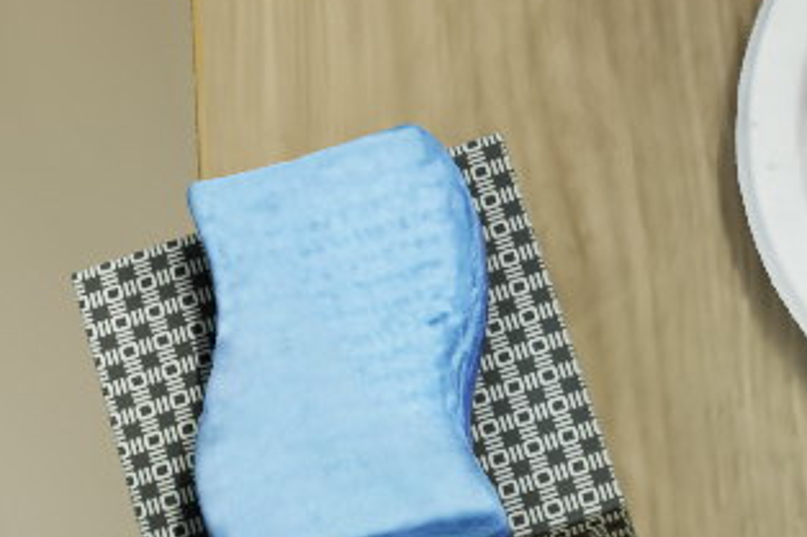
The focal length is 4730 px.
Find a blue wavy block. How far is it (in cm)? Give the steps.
Location: (307, 381)
Endpoints: (208, 381), (480, 358)
Size in the image = √((480 − 208)² + (381 − 358)²) = 273 px
True size ≈ 6.5 cm
Depth = focal length × true size ÷ size in the image = 4730 × 6.5 ÷ 273 = 112.6 cm
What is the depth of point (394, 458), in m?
1.091
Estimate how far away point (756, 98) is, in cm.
119.4
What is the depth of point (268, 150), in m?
1.239
